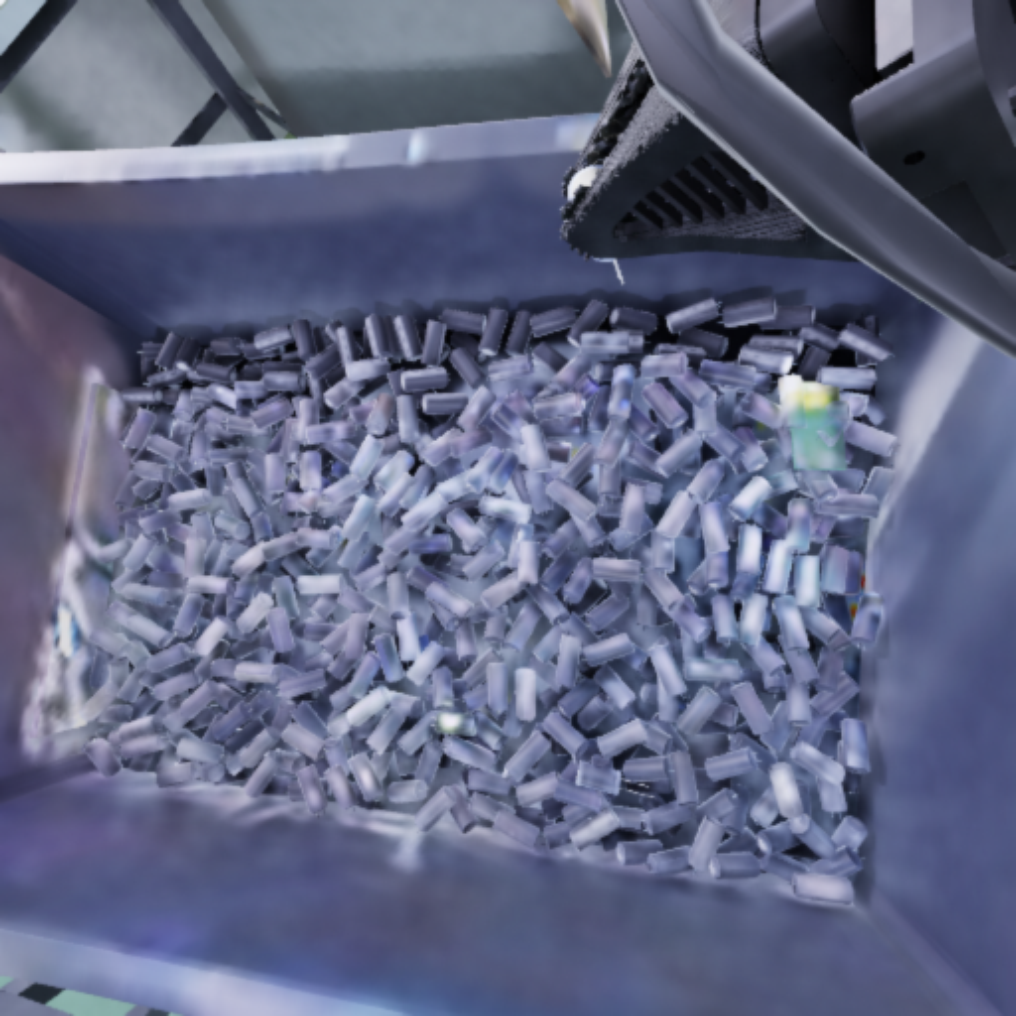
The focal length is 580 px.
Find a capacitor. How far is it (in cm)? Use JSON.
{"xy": [711, 699], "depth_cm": 33.5}
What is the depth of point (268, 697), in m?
0.404
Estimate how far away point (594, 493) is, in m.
0.362
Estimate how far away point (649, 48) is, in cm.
5.1
